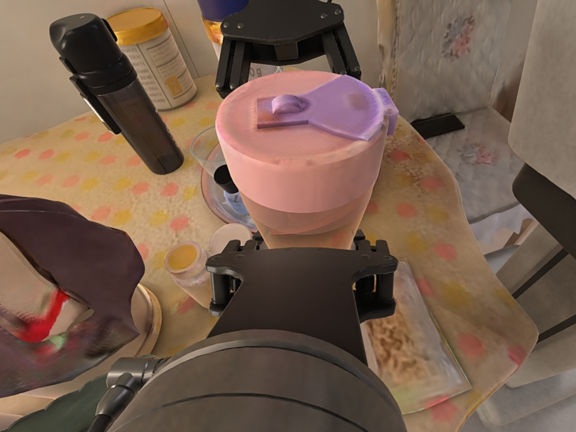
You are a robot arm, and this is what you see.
Distance from the end of the fingers to the black bottle near (135, 114), please.
A) 0.880 m
B) 0.434 m
-> B) 0.434 m
